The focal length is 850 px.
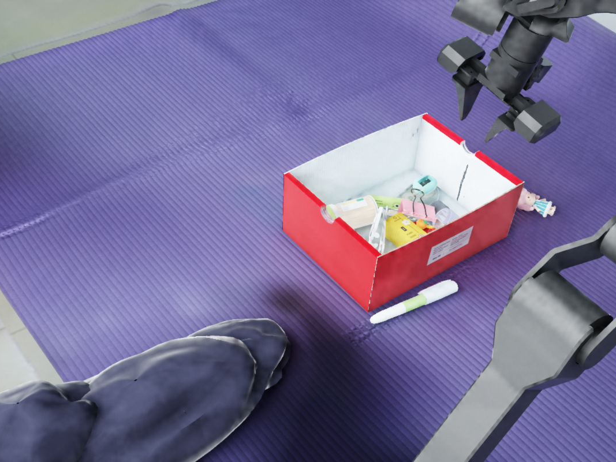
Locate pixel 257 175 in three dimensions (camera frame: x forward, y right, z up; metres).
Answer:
(1.337, -0.080, 0.087)

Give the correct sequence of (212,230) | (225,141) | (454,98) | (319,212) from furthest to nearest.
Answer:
(454,98), (225,141), (212,230), (319,212)

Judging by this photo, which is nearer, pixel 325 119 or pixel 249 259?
pixel 249 259

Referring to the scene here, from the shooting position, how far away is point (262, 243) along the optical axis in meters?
1.23

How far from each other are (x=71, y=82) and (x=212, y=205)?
16.70 inches

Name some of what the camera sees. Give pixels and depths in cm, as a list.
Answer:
- pink binder clip (410,211): 120.5 cm

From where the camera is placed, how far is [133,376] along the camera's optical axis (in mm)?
911

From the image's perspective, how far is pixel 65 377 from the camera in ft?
3.38

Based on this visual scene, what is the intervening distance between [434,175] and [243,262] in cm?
34.7

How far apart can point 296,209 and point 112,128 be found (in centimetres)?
40.7

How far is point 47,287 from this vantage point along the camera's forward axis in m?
1.14

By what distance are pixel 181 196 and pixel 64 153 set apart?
21.9 centimetres

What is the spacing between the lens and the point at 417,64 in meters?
1.61

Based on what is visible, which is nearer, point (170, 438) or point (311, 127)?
point (170, 438)

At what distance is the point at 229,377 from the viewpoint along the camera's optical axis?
95.5 cm

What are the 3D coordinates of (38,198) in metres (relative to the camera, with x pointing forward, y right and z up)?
(1.271, -0.407, 0.048)

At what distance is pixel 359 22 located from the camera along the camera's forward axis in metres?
1.72

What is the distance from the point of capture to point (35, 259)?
1.18 metres
